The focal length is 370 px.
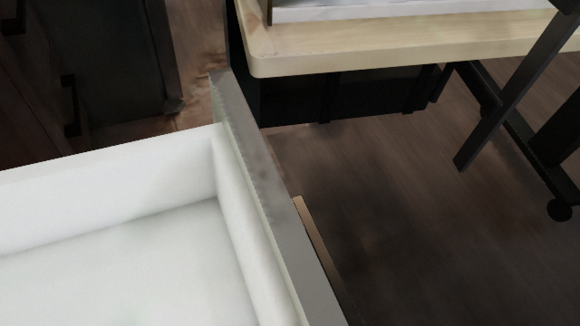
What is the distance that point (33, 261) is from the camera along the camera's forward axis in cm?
30.5

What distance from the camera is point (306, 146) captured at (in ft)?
4.358

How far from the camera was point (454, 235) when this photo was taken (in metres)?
1.164

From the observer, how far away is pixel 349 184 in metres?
1.246

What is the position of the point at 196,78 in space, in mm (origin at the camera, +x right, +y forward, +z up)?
(-377, 1488, 341)

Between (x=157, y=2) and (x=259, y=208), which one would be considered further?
(x=157, y=2)

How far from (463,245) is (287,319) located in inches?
42.93

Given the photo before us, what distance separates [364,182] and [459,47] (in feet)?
3.129

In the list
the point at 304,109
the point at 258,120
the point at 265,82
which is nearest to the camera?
the point at 258,120

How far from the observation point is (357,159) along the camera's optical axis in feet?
4.304

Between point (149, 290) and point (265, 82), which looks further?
point (265, 82)

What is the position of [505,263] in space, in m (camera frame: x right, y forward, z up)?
(0.653, 1.122, -0.306)

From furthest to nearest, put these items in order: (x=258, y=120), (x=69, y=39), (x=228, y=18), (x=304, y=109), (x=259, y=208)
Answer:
(x=69, y=39)
(x=304, y=109)
(x=258, y=120)
(x=228, y=18)
(x=259, y=208)

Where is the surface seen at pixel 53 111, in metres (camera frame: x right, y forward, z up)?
(-0.534, 0.833, 0.115)

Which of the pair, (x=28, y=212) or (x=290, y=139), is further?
(x=290, y=139)

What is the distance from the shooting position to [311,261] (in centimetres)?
21.1

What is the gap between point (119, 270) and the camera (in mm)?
307

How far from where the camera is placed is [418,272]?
1.082m

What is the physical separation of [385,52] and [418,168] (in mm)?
1075

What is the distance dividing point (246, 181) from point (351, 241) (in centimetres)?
91.9

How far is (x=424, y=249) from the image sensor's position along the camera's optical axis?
1.127 metres

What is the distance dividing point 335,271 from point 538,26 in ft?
0.954

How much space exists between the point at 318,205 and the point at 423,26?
0.897 m
